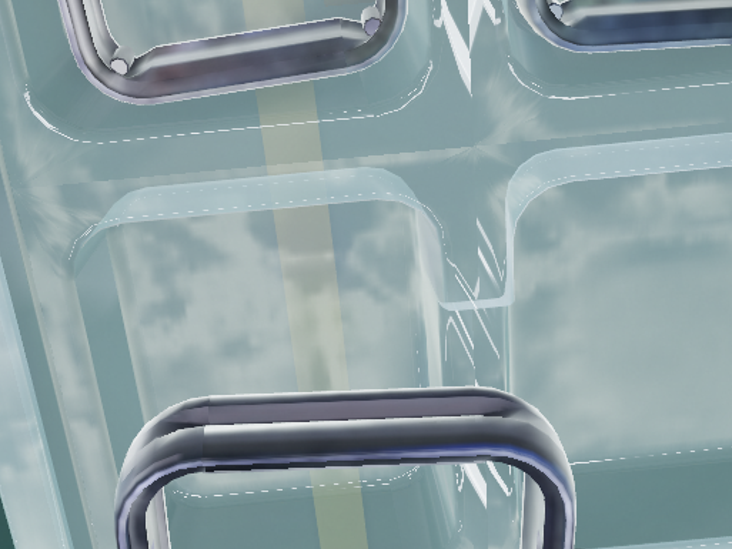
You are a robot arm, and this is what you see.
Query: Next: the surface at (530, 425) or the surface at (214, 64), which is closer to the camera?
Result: surface at (530, 425)
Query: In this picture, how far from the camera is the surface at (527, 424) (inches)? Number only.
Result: 3.9
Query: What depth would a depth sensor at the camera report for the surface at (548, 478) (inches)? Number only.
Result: 3.9
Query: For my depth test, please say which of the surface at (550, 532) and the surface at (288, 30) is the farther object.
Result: surface at (288, 30)
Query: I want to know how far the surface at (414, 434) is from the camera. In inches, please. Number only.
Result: 3.8
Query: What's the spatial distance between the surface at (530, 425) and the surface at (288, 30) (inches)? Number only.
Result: 2.7
